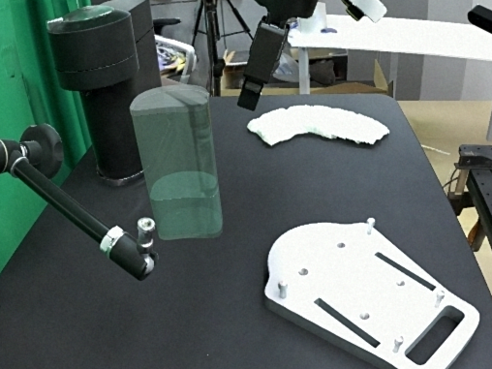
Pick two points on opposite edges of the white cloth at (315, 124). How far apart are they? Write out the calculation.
Real size ≈ 28.1 cm
Endpoints: (247, 126), (380, 123)
Size in the image = √((380 - 247)² + (126 - 123)²) = 133 px
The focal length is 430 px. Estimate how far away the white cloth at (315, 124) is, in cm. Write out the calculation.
Distance from the camera = focal length × real size / size in the image = 430 × 28.1 / 133 = 90.8 cm
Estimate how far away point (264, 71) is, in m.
0.43
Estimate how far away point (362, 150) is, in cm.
79.8
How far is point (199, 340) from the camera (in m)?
0.46
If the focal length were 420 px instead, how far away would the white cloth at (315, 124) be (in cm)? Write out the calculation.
Distance from the camera = focal length × real size / size in the image = 420 × 28.1 / 133 = 88.7 cm
